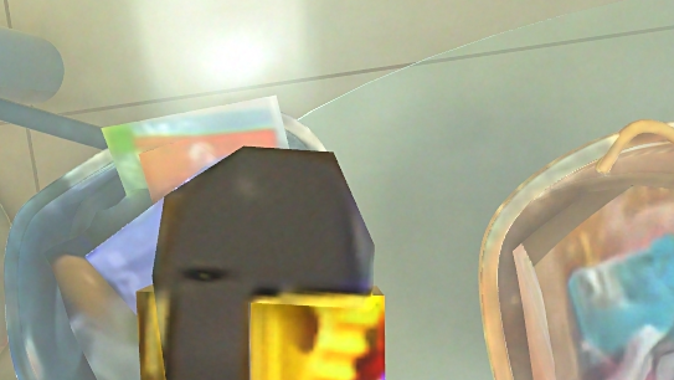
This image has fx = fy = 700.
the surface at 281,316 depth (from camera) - 10.0cm.
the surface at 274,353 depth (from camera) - 10.1cm.
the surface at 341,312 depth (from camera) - 10.1cm.
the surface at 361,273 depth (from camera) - 9.7cm.
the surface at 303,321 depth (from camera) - 10.1cm.
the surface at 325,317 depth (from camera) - 10.1cm.
